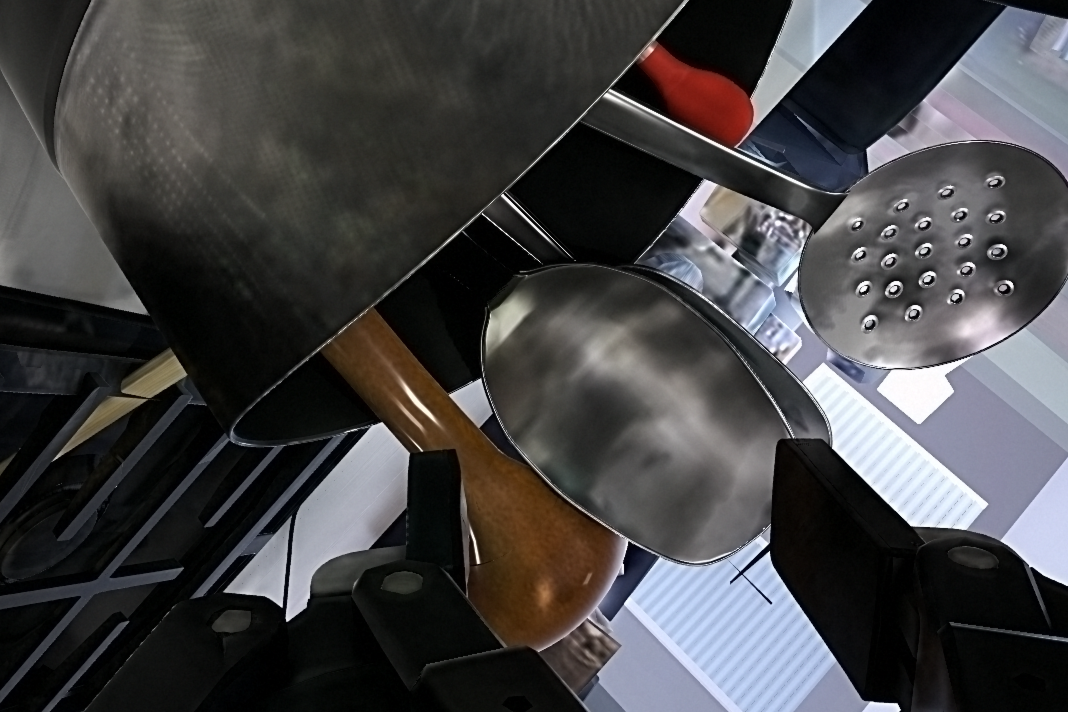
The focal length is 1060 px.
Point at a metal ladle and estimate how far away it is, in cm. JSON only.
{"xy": [620, 405], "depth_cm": 31.2}
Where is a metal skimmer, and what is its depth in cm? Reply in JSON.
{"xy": [1047, 240], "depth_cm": 33.1}
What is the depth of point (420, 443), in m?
0.300
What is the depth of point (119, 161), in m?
0.259
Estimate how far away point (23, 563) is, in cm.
54.9
